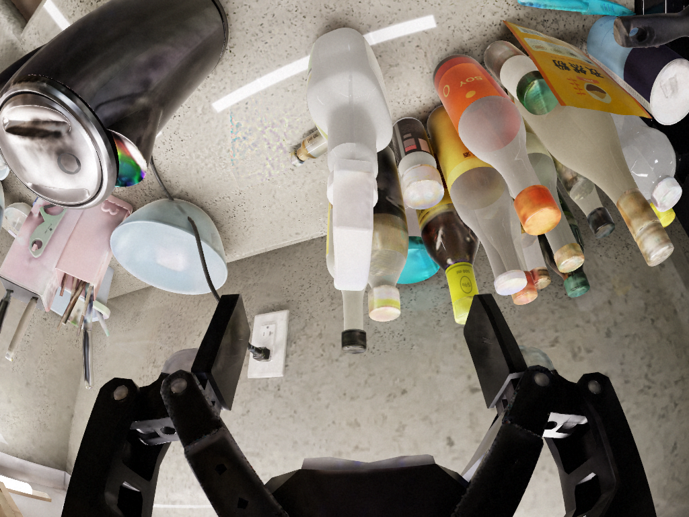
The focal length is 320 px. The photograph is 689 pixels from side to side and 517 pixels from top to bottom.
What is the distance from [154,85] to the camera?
181mm

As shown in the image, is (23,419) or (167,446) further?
(23,419)

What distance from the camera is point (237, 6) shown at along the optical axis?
0.865ft

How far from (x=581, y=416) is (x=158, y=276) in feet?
2.22

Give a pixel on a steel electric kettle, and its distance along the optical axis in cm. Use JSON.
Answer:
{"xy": [52, 110], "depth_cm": 11.9}

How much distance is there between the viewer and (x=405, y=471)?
0.06 metres

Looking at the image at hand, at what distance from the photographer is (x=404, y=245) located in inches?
13.17

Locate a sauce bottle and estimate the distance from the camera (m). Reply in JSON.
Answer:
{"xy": [496, 118], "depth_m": 0.234}

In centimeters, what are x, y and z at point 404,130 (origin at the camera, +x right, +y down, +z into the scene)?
(7.5, -16.0, 37.3)

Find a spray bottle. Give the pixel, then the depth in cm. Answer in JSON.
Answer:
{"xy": [342, 58], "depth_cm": 23.3}

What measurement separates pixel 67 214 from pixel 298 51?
1.576 feet

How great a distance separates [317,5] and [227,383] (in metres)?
0.36

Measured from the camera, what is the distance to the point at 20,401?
18.93 inches

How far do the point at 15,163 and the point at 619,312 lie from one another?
2.111 feet

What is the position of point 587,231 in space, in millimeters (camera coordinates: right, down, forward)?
(370, -42, 391)

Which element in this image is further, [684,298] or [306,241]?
[306,241]

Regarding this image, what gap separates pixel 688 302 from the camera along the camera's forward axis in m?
0.26

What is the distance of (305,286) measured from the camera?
54.9cm

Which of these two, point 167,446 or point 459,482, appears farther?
point 167,446

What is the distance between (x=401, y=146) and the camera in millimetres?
363
